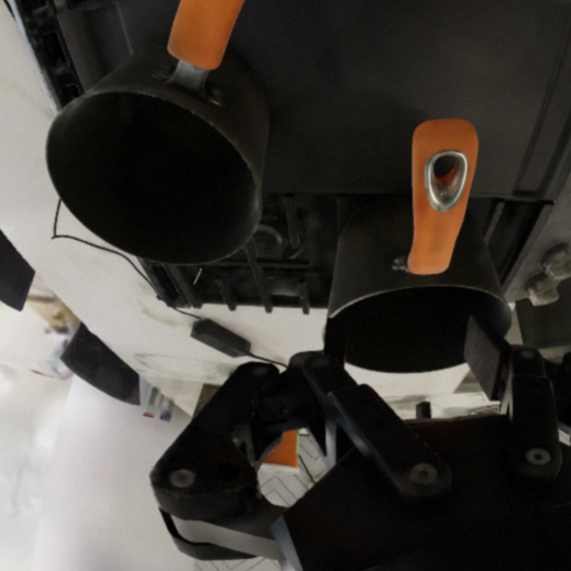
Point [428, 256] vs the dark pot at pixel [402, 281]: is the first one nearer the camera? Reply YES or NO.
YES
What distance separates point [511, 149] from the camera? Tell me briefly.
Approximately 31.5 centimetres.
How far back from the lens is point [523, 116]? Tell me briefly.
Roughly 28.2 centimetres from the viewpoint.
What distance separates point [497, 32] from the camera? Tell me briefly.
About 22.5 centimetres.
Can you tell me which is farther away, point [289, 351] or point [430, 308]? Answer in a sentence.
That's point [289, 351].
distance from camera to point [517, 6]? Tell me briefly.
Somewhere near 20.1 centimetres.
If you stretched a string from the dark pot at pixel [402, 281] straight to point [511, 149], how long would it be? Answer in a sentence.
They're about 17.6 centimetres apart.
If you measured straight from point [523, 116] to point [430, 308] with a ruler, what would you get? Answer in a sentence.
I get 26.1 centimetres.
